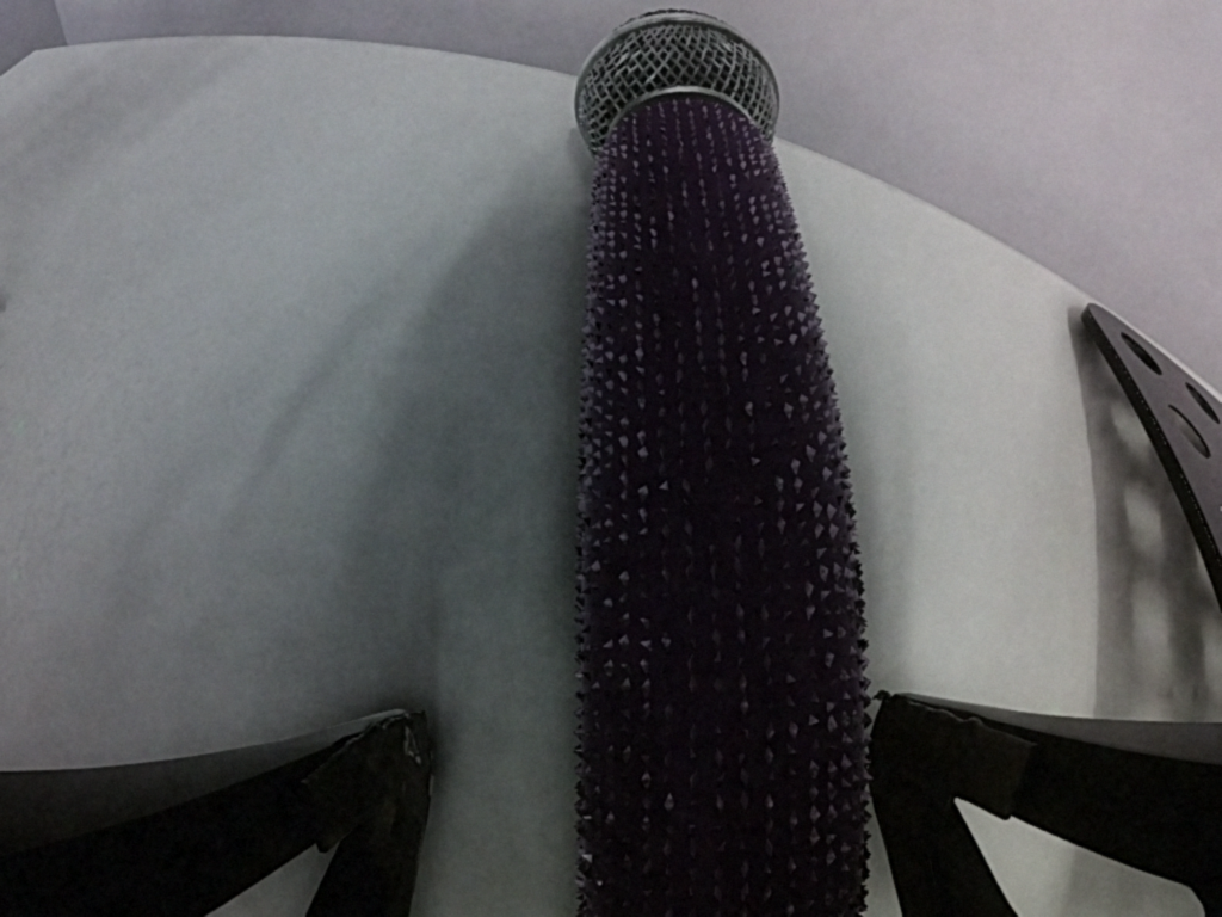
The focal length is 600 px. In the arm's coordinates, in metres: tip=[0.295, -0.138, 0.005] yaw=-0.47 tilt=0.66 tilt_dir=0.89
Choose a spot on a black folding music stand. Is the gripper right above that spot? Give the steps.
Black folding music stand: pixel (1166, 388)
Spot straight below the gripper: (643, 756)
Gap right in the image ≈ 0.179 m
Gap up in the image ≈ 0.085 m
Image right, in the arm's axes = (cos(yaw), sin(yaw)) = (cos(-0.47), sin(-0.47)) = (0.892, -0.453)
Image up, in the arm's axes = (-sin(yaw), cos(yaw)) = (0.453, 0.892)
Move = gap right × image right + gap up × image up = 0.179 × (0.892, -0.453) + 0.085 × (0.453, 0.892) = (0.198, -0.005) m
New position = tip + move = (0.295, -0.138) + (0.198, -0.005) = (0.493, -0.143) m
Length of the move = √(0.198² + (-0.005)²) = 0.198 m
Lined up (within 0.02 m)? 0.198 ≥ 0.02, so no
